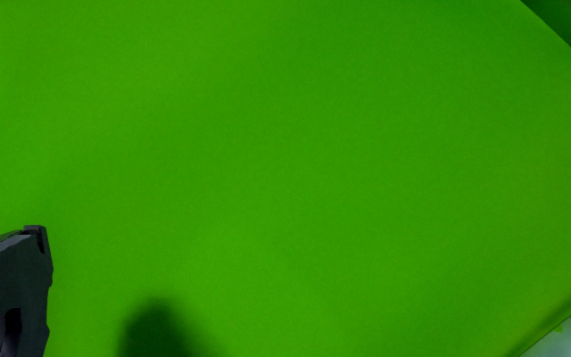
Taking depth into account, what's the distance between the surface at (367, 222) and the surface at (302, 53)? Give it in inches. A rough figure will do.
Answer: ~2 inches.
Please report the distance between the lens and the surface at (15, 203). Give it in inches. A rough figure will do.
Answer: ~5 inches.
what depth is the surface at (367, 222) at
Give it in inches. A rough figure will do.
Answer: ~5 inches.
